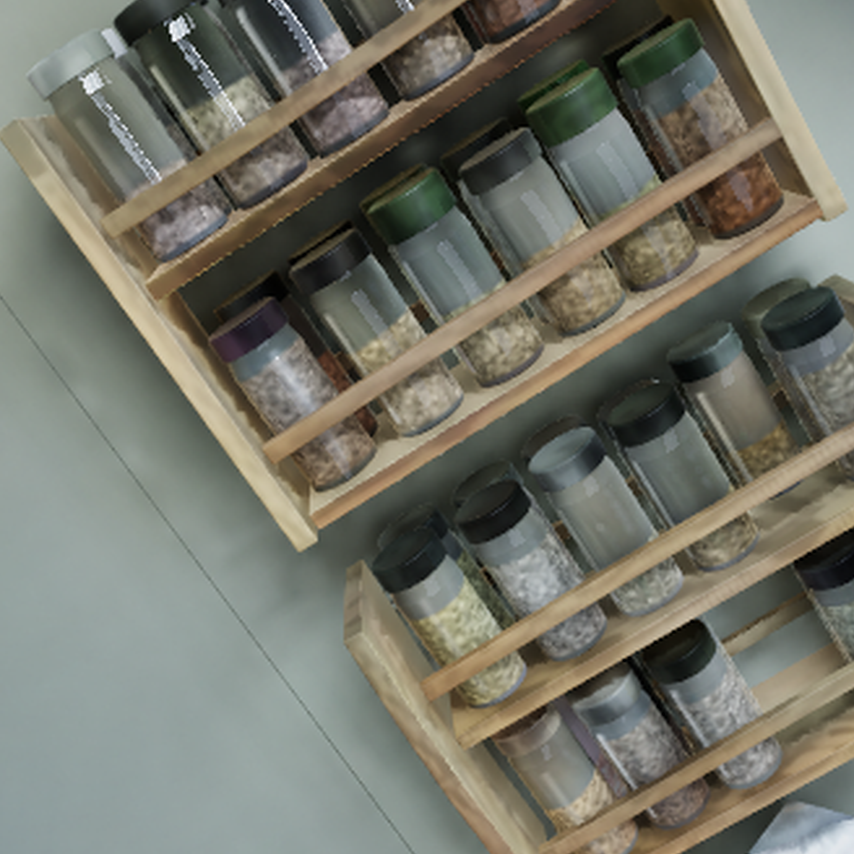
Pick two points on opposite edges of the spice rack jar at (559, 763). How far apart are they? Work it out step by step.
Real size ≈ 3.9 cm
Endpoints: (526, 786), (583, 747)
Size in the image = √((583 − 526)² + (786 − 747)²) = 69 px
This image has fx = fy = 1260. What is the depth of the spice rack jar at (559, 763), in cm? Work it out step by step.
Distance from the camera = focal length × real size ÷ size in the image = 1260 × 3.9 ÷ 69 = 71.2 cm
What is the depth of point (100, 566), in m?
0.736
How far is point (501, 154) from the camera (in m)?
0.593
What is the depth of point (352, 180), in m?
0.687
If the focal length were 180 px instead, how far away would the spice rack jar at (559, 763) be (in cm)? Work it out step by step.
Distance from the camera = focal length × real size ÷ size in the image = 180 × 3.9 ÷ 69 = 10.2 cm
